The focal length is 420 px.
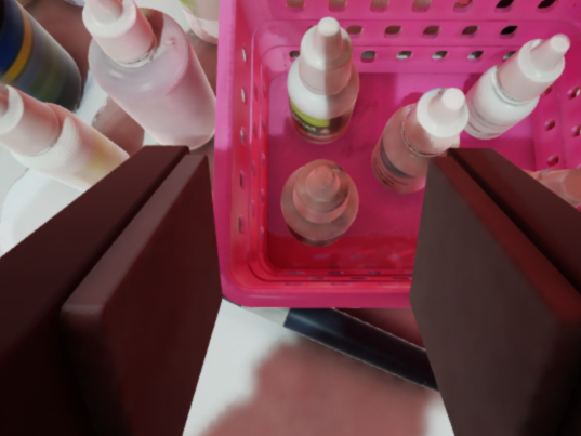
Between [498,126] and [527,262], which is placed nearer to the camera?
[527,262]

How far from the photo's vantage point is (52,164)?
152mm

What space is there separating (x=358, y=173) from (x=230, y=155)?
7.7 cm

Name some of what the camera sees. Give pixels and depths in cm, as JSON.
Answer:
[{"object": "dropper bottle", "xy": [333, 119], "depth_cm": 17.1}]

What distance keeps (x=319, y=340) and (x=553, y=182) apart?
0.106 m

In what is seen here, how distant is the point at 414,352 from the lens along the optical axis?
17.5 centimetres

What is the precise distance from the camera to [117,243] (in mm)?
39

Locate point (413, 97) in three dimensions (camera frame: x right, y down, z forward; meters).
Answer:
(0.061, -0.059, 0.204)

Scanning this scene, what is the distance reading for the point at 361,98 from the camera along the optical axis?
0.673 feet

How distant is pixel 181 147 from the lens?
0.062 m

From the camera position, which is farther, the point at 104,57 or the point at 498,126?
the point at 498,126

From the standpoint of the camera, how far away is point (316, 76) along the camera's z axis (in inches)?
5.76

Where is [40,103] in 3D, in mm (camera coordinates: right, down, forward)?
(-82, -38, 142)

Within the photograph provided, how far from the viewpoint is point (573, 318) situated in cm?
2.9

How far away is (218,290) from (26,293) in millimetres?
40

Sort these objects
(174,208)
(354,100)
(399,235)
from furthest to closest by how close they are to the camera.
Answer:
(399,235), (354,100), (174,208)

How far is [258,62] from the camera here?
0.184m

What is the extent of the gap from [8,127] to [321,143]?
0.397 feet
